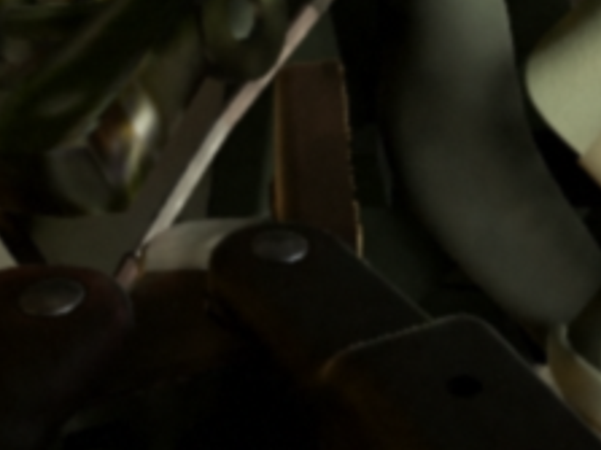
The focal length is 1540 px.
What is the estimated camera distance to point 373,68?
422 mm

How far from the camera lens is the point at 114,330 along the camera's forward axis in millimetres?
116

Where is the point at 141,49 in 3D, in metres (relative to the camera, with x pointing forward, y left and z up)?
(0.300, 0.031, 0.034)

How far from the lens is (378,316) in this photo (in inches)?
4.41

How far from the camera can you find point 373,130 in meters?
0.43

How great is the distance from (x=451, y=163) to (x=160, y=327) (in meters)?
0.29

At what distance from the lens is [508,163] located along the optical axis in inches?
16.03

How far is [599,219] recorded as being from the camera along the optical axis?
540 millimetres

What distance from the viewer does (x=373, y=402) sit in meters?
0.10

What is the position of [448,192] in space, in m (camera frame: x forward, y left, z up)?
(0.409, -0.039, 0.009)

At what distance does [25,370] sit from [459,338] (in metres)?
0.03

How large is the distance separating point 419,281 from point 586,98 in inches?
5.69

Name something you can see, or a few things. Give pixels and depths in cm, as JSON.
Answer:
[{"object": "hand controller", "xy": [499, 227], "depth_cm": 41.2}]

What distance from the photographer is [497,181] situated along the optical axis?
1.335ft
